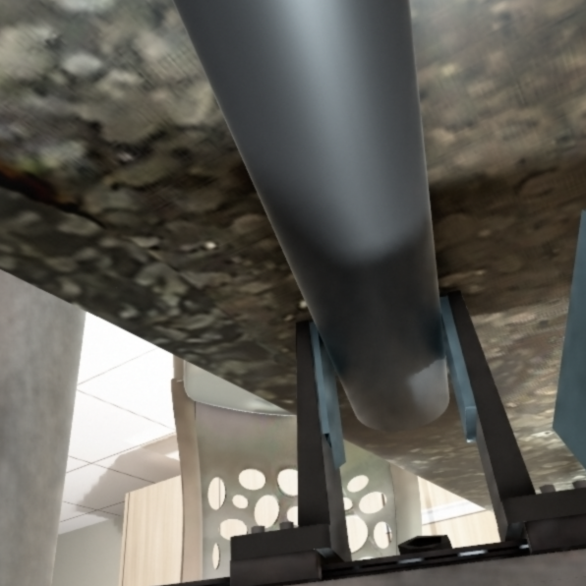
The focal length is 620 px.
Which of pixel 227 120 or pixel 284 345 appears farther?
pixel 284 345

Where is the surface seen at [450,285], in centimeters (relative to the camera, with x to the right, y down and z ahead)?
(4.8, -0.2, 19.0)

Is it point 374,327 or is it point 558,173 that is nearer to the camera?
point 558,173

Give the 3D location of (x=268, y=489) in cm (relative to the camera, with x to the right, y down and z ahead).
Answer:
(-3.8, 30.9, 97.4)

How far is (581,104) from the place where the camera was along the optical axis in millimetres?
135

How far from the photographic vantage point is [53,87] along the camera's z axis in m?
0.121

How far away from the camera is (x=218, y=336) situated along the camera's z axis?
0.205 metres

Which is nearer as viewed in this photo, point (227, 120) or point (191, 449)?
point (227, 120)

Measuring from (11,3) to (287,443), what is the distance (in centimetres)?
98.5

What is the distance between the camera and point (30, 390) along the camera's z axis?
27.8 cm

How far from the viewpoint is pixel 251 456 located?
0.995m

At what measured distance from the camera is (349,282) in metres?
0.158

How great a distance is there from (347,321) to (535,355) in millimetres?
99

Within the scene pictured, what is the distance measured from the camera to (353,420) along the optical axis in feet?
0.898

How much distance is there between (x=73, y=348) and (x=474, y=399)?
0.735ft

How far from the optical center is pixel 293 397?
24.9 cm

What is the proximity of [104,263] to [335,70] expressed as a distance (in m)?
0.090
